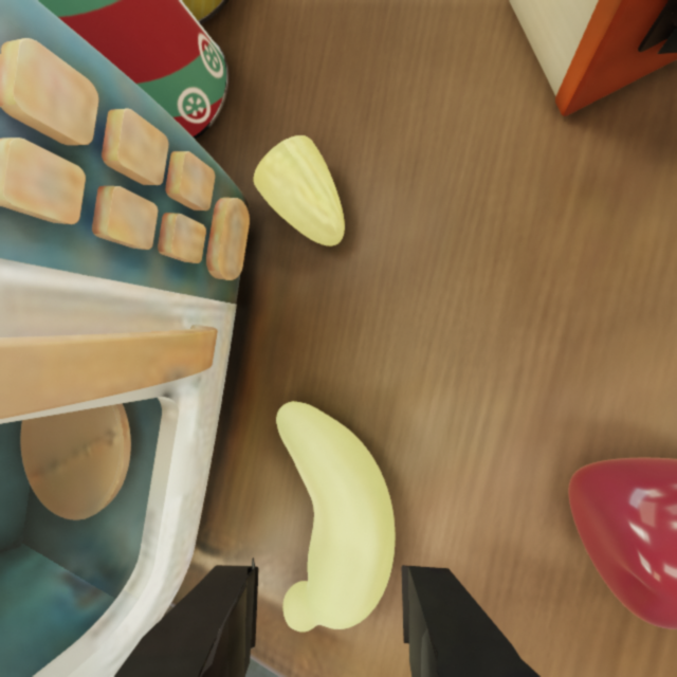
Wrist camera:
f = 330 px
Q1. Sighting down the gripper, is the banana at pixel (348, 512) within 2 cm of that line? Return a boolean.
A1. True

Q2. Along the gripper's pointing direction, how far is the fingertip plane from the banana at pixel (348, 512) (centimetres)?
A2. 3 cm

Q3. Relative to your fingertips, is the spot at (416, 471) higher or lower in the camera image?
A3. Higher

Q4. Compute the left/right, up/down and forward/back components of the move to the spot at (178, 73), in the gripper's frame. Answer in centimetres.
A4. 7 cm to the left, then 19 cm up, then 6 cm forward

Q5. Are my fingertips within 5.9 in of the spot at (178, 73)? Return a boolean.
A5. False

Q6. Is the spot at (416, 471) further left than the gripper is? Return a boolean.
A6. False

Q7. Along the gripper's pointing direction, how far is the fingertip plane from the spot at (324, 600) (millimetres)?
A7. 32 mm

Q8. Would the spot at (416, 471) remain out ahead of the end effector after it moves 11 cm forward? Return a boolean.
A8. False

